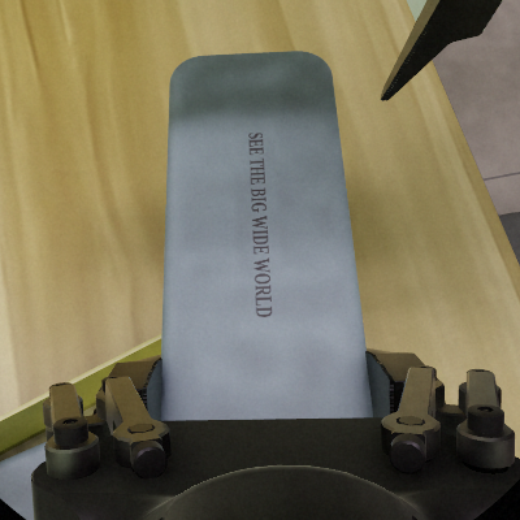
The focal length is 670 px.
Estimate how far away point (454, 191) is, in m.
0.414
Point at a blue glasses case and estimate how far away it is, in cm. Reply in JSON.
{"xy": [271, 157], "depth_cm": 24.9}
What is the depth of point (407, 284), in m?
0.388
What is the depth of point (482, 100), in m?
1.365
